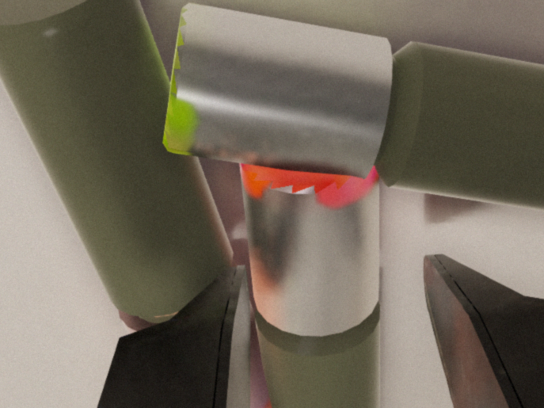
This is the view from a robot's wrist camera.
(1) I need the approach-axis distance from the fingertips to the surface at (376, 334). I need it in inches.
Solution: 0.2 inches
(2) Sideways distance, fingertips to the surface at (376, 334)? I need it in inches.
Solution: Right: 0.3 inches
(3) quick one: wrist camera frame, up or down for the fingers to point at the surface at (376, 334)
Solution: Down
